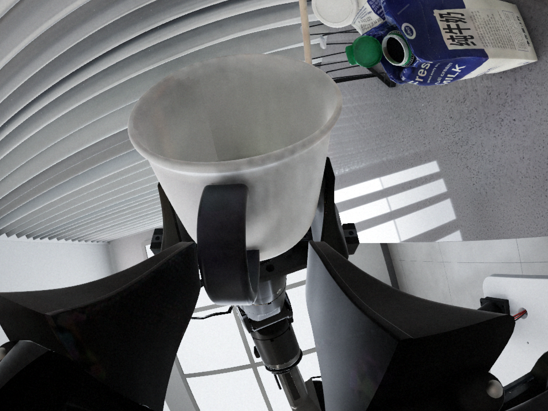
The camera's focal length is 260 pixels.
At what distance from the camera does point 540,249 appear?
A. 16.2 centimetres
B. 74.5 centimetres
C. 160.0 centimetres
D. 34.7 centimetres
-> B.
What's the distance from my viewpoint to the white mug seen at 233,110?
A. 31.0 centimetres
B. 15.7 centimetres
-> B.
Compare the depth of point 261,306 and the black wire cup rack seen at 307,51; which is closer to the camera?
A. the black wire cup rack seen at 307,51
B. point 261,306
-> B.
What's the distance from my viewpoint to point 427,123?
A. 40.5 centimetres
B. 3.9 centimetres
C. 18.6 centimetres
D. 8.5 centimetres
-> A.
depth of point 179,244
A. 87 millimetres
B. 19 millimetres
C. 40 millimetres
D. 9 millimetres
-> A.
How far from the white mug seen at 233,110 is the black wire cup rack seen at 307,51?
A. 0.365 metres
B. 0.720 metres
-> A.
